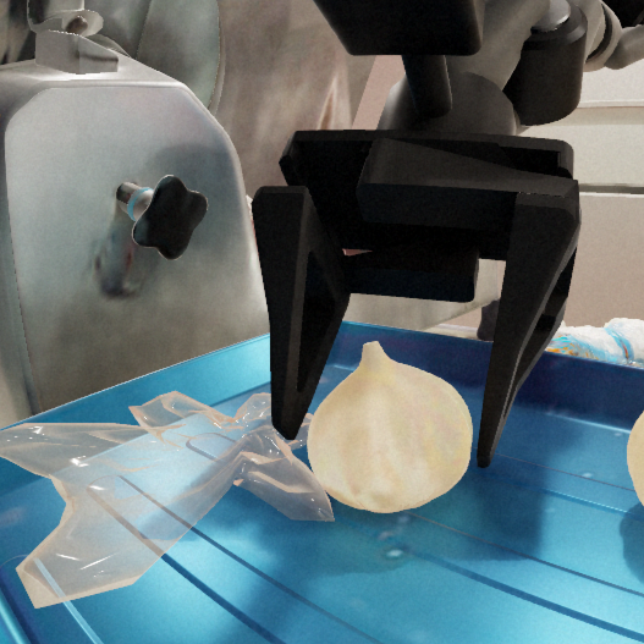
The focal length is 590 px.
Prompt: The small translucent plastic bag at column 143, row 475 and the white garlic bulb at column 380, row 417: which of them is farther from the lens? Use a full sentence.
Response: Of the pair the small translucent plastic bag at column 143, row 475 and the white garlic bulb at column 380, row 417, the one farther out is the small translucent plastic bag.

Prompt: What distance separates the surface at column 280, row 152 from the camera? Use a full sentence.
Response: The surface at column 280, row 152 has a depth from the camera of 26.3 inches.

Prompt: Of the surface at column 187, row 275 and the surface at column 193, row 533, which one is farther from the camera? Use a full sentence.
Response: Of the surface at column 193, row 533 and the surface at column 187, row 275, the one farther from the camera is the surface at column 187, row 275.

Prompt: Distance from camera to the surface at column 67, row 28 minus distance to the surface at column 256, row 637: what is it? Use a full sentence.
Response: The offset in depth of the surface at column 67, row 28 relative to the surface at column 256, row 637 is 9.0 inches.

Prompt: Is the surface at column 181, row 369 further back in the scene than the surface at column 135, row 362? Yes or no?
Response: no

